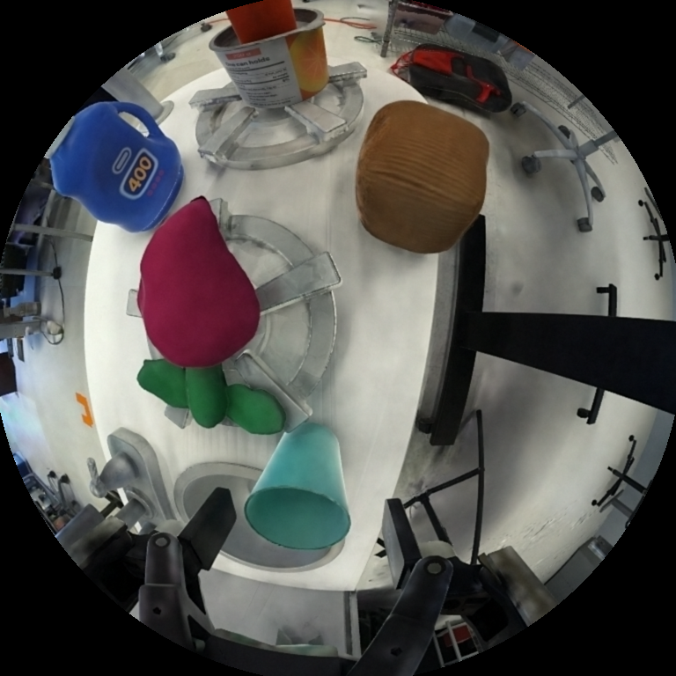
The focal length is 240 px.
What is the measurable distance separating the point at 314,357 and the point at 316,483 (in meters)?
0.066

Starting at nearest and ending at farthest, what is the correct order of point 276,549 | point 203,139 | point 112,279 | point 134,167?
point 134,167
point 203,139
point 112,279
point 276,549

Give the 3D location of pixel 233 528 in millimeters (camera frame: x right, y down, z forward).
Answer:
(-119, 217, 192)

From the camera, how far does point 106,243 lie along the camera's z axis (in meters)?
0.128

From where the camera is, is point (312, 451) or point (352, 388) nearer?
point (312, 451)

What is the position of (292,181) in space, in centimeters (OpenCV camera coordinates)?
(-2.9, -10.0, 12.8)

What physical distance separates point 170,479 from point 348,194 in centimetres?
27.0

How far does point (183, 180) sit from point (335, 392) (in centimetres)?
19.2

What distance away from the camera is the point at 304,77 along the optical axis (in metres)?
0.077

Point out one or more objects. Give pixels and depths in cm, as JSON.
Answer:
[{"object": "magenta toy", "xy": [205, 315], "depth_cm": 7.5}, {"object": "teal cup", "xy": [296, 479], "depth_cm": 8.3}, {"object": "office chair", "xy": [532, 164], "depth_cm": 47.1}, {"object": "metal can", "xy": [298, 79], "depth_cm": 7.8}, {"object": "backpack", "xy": [429, 86], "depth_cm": 43.4}, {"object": "blue bottle", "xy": [125, 183], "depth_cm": 7.5}]

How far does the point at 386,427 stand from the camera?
14.6 centimetres

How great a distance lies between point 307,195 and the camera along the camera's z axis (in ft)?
0.426

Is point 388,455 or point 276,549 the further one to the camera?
point 276,549

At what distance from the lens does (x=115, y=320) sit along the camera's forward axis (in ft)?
0.446

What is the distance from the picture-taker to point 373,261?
0.135 meters

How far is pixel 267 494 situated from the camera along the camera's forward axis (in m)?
0.105

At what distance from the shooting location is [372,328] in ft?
0.457

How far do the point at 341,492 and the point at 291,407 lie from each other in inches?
1.92
